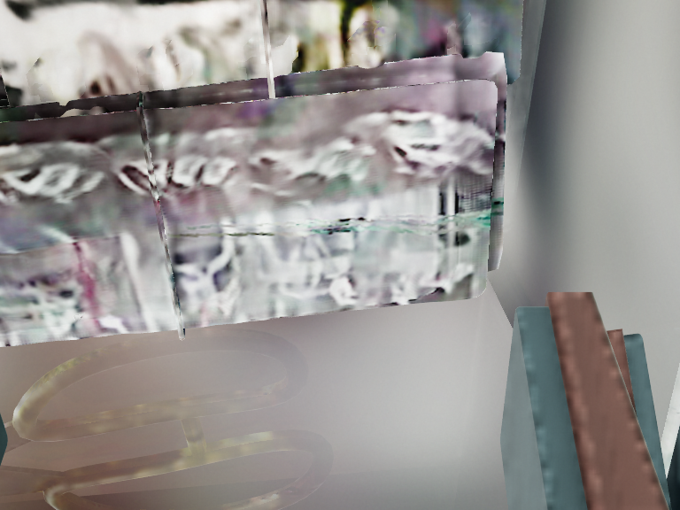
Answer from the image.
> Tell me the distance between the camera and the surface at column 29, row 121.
18.7 centimeters
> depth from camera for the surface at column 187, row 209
20.3 centimeters
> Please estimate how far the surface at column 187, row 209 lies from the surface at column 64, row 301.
3.2 centimeters
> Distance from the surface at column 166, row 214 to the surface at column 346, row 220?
3.4 centimeters
